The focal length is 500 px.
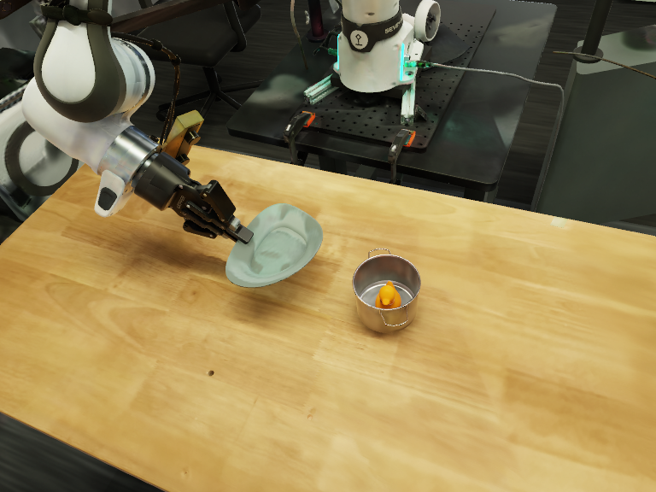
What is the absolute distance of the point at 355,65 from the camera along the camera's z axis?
101.5 centimetres

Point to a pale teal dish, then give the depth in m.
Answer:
[279,234], 0.777 m

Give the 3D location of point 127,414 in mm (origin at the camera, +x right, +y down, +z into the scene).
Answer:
(-275, 232, 683)

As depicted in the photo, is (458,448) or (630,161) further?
(630,161)

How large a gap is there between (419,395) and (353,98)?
692 millimetres

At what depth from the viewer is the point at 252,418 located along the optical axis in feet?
2.167

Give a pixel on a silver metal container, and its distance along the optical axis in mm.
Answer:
(389,265), 742 mm

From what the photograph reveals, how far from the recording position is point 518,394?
64.3cm

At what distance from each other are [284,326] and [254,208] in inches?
10.44

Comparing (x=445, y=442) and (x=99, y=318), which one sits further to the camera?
(x=99, y=318)

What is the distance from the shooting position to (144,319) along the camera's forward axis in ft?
2.566

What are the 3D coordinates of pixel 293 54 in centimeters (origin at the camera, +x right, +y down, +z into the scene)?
(-8.9, -49.2, 127.5)

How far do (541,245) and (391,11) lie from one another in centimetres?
51.6

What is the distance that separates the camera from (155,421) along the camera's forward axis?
0.672 meters

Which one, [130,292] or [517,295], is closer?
[517,295]

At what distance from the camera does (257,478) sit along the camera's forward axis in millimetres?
610

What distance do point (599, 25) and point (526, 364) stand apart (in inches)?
31.71

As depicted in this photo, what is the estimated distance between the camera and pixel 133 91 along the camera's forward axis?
0.637 meters

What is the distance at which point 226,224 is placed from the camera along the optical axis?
0.733 meters
